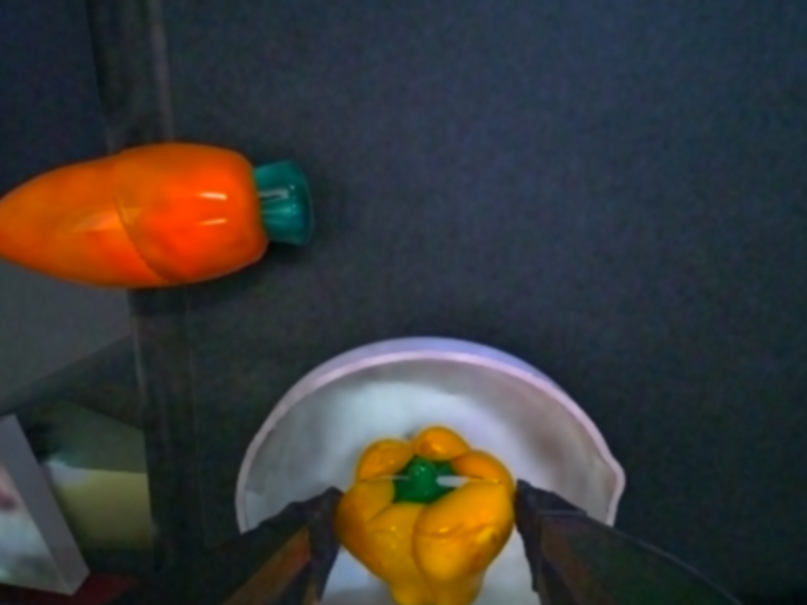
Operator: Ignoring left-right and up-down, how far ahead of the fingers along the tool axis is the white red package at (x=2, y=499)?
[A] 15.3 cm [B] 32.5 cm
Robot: [A]
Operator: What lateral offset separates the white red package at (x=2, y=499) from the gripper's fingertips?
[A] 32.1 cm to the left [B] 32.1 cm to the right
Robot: [A]
